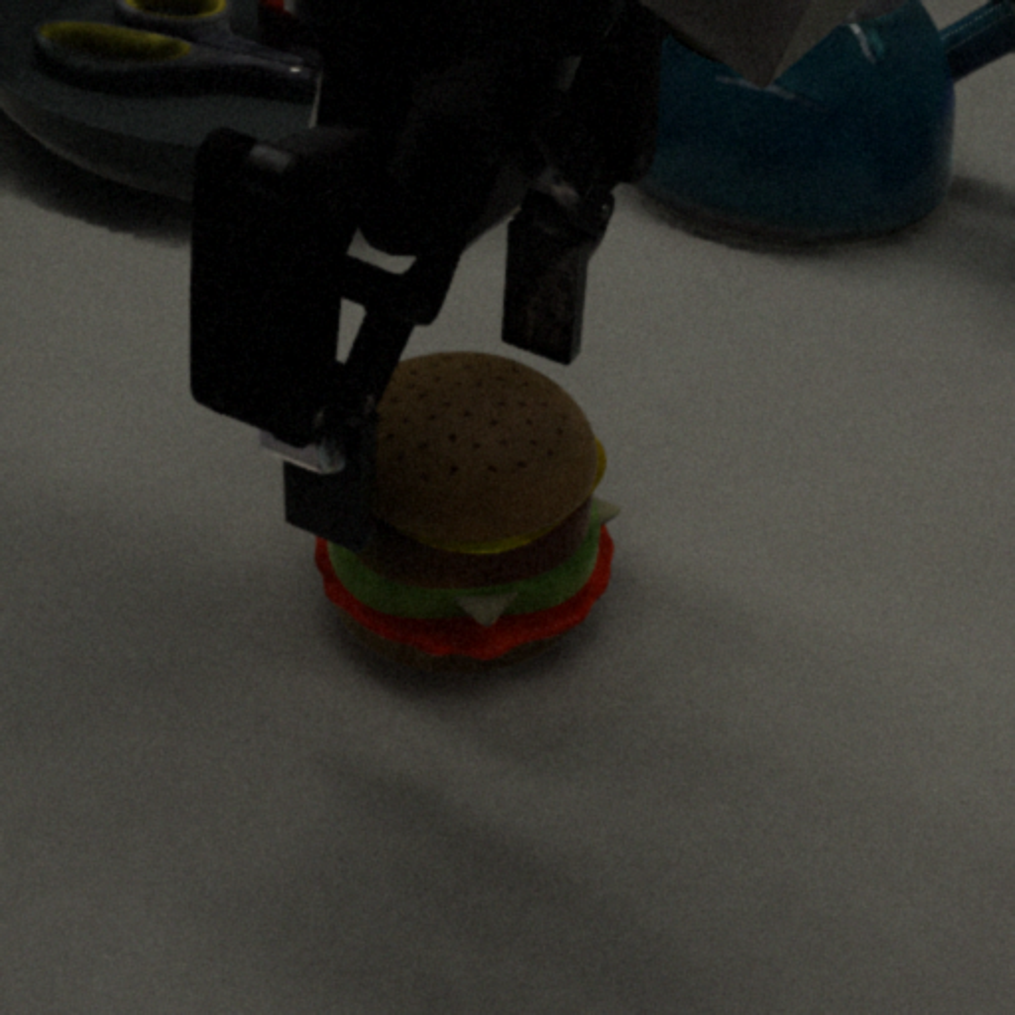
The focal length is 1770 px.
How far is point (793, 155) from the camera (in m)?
0.60
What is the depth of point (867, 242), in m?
0.62
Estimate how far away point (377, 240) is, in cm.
38.1
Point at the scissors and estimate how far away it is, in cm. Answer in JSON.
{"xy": [161, 40], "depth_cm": 69.2}
